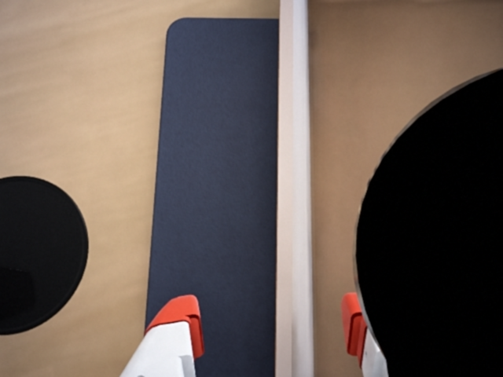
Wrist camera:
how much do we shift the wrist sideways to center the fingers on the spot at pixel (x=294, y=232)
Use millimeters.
Right by 3 mm.

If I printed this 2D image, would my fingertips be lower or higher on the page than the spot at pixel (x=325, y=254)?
Lower.

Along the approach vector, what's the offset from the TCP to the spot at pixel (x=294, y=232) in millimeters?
About 14 mm.

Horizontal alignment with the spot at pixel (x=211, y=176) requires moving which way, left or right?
Left.

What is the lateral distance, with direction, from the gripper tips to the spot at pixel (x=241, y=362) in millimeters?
Left by 10 mm.

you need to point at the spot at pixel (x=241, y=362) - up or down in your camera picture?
Down.

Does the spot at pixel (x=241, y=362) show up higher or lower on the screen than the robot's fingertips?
Lower.

